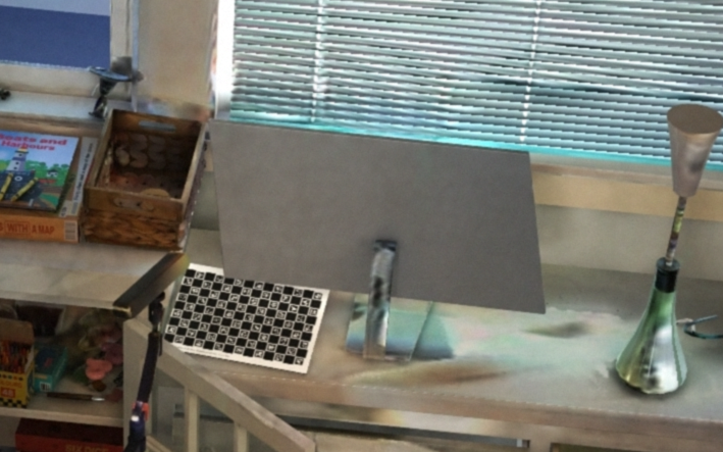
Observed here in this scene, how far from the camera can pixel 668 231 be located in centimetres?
477.8

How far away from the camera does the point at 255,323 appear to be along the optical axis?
4548mm

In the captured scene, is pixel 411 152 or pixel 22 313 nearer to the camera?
pixel 411 152

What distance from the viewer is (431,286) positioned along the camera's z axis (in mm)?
4528

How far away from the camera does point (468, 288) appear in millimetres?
4522

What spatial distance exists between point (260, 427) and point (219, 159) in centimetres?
53.2

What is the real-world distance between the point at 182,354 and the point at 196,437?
173mm

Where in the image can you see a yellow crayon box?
[16, 388]

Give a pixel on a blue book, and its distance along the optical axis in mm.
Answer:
(27, 153), 4571 mm

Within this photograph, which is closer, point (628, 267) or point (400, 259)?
point (400, 259)

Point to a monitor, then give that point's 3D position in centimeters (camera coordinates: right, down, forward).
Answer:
[430, 197], at (13.0, -5.4, 441.6)

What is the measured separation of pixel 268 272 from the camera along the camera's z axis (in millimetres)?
4552

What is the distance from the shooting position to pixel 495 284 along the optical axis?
14.796 feet

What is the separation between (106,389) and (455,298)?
2.392ft

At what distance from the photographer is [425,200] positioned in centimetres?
442.1

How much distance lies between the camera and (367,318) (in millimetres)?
4479

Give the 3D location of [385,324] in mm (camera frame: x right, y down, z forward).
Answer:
(47, 188, 4480)

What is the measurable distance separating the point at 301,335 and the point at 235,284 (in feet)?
0.591

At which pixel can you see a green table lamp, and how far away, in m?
[691,134], 4.173 m

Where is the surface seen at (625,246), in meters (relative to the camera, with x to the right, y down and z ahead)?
(0.540, 0.042, 4.806)
